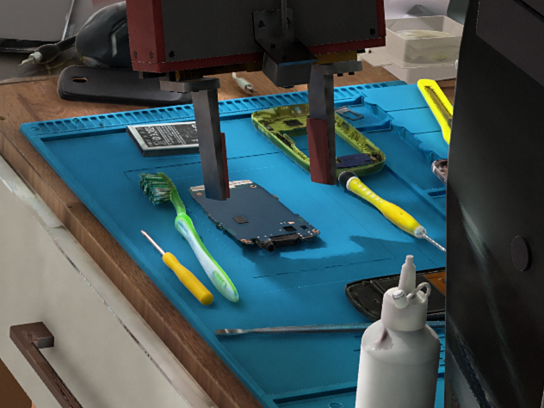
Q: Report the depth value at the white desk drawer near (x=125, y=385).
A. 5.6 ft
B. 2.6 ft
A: A
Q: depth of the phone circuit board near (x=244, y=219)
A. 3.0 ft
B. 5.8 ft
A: B
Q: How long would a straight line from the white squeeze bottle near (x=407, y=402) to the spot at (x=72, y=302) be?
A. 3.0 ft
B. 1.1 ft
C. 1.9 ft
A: B
